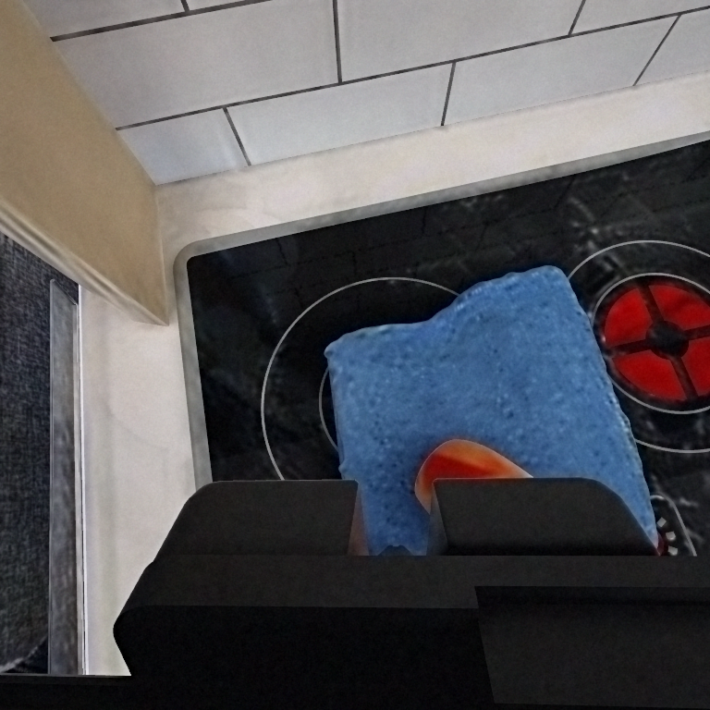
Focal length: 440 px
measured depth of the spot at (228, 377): 18.3 cm
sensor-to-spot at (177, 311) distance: 19.5 cm
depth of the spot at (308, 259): 19.8 cm
